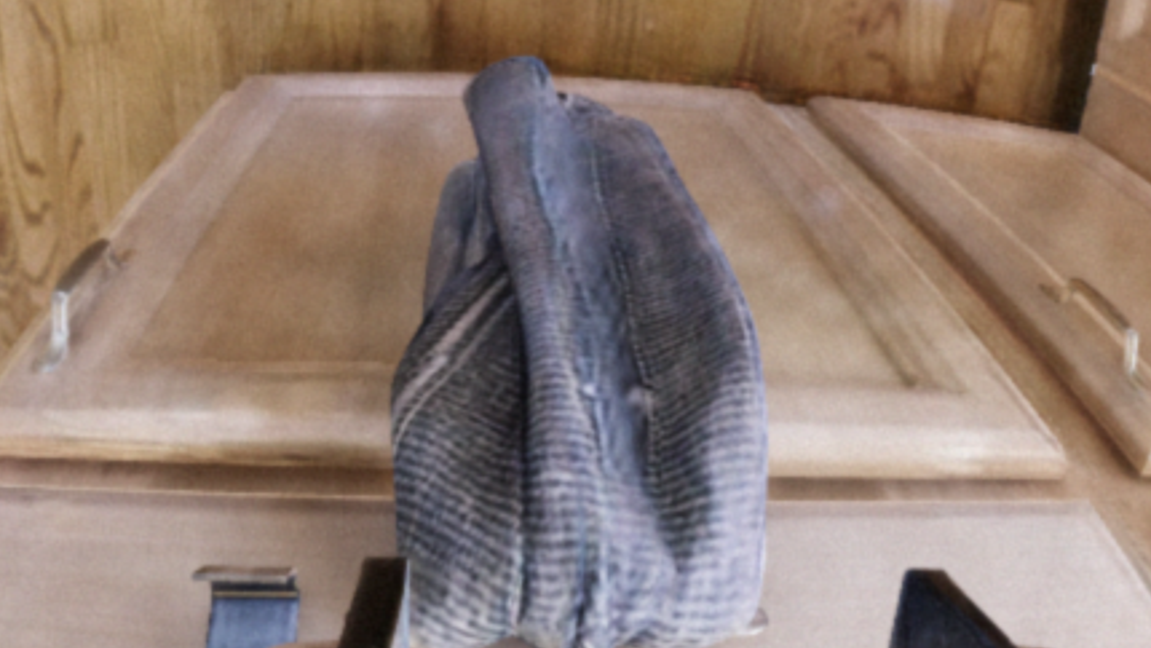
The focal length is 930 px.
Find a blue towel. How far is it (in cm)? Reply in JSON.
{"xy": [614, 469], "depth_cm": 25.9}
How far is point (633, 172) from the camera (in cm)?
41.2
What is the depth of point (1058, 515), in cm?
31.7
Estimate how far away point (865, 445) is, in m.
0.36
